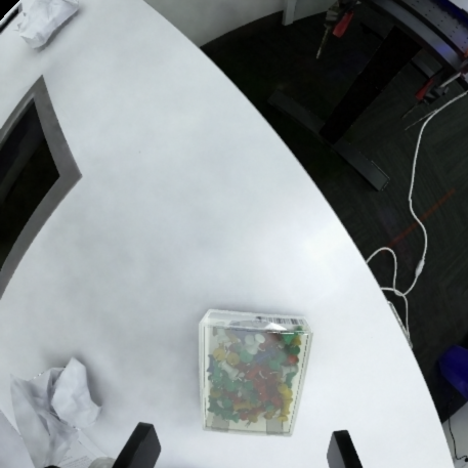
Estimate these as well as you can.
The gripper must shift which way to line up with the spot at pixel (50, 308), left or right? Left
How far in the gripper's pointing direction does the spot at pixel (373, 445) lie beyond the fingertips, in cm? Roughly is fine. ~6 cm
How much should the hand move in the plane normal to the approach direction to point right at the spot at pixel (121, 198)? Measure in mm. Left by 90 mm and up by 123 mm
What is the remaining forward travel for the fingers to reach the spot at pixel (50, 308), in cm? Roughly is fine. ~6 cm
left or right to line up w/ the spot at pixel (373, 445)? Right
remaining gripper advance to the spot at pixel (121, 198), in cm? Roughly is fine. ~6 cm
